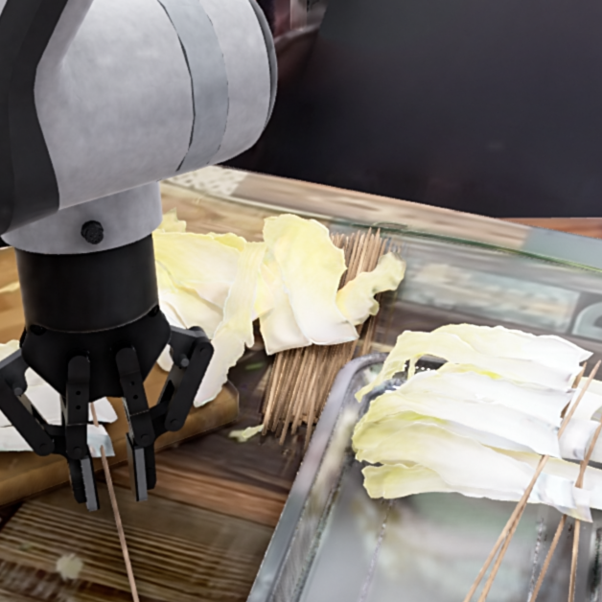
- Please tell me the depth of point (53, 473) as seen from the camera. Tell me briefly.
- Maybe 813 mm.
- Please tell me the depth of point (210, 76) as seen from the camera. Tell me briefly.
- Maybe 570 mm.
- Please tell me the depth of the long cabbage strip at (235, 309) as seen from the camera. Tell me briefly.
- Maybe 931 mm.
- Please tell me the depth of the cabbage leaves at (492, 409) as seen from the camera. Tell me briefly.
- Maybe 770 mm.
